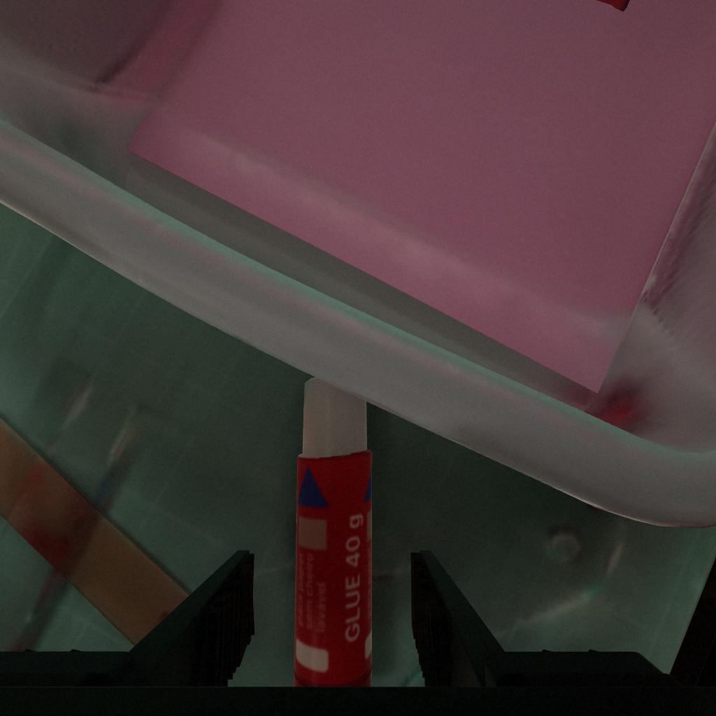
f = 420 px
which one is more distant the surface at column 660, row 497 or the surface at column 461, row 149 the surface at column 461, row 149
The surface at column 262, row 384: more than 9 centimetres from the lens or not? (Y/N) Y
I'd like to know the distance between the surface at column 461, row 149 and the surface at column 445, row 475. 13.6 centimetres
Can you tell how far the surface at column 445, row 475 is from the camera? 17.3 centimetres
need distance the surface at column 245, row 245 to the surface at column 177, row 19 9.5 centimetres
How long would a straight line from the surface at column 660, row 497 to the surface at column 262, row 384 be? 13.8 centimetres
